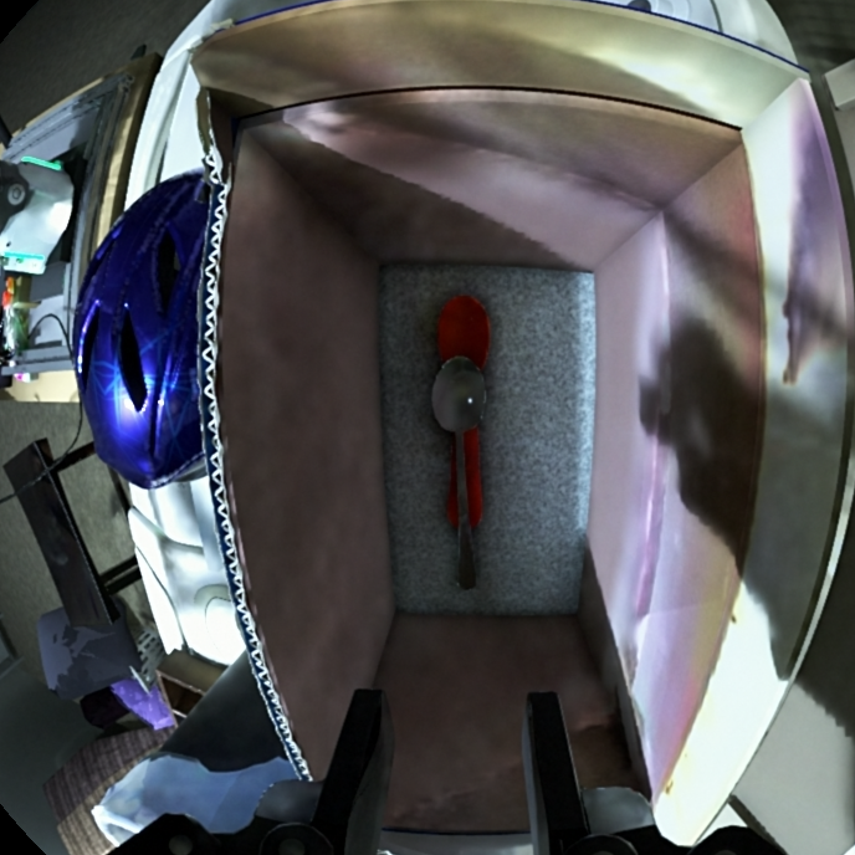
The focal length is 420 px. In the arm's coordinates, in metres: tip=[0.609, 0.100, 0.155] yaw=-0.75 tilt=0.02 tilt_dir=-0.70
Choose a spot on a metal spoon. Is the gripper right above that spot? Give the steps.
Metal spoon: at (460, 397)
Going straight down, the gripper lands at: (461, 473)
Error right in the picture ≈ 0.000 m
Error up in the picture ≈ 0.052 m
Picture right, in the arm's axes = (cos(yaw), sin(yaw)) = (cos(-0.75), sin(-0.75)) = (0.732, -0.682)
Picture up, in the arm's axes = (-sin(yaw), cos(yaw)) = (0.682, 0.732)
Move = error right × picture right + error up × picture up = 0.000 × (0.732, -0.682) + 0.052 × (0.682, 0.732) = (0.035, 0.038) m
Target = tip + move = (0.609, 0.100) + (0.035, 0.038) = (0.644, 0.138) m
Length of the move = √(0.035² + 0.038²) = 0.052 m
Lined up (within 0.02 m)? 0.052 ≥ 0.02, so no
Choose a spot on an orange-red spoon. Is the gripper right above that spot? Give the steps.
Orange-red spoon: at (460, 313)
Going straight down, the gripper lands at: (461, 473)
Error right in the picture ≈ -0.001 m
Error up in the picture ≈ 0.107 m
Picture right, in the arm's axes = (cos(yaw), sin(yaw)) = (cos(-0.75), sin(-0.75)) = (0.732, -0.682)
Picture up, in the arm's axes = (-sin(yaw), cos(yaw)) = (0.682, 0.732)
Move = error right × picture right + error up × picture up = -0.001 × (0.732, -0.682) + 0.107 × (0.682, 0.732) = (0.072, 0.079) m
Target = tip + move = (0.609, 0.100) + (0.072, 0.079) = (0.681, 0.179) m
Length of the move = √(0.072² + 0.079²) = 0.107 m
Lined up (within 0.02 m)? 0.107 ≥ 0.02, so no
